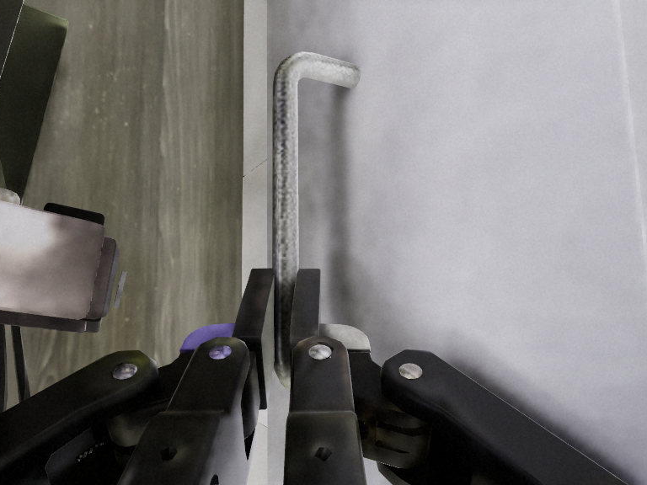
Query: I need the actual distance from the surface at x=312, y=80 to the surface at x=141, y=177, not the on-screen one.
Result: 72.1 cm
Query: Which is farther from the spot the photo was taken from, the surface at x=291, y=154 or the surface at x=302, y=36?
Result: the surface at x=302, y=36
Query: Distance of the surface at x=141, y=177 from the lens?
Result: 83.1 cm
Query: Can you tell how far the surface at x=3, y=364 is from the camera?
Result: 22.9 cm
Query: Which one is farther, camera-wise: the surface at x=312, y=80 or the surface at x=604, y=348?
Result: the surface at x=312, y=80
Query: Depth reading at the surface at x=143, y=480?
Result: 6.5 cm
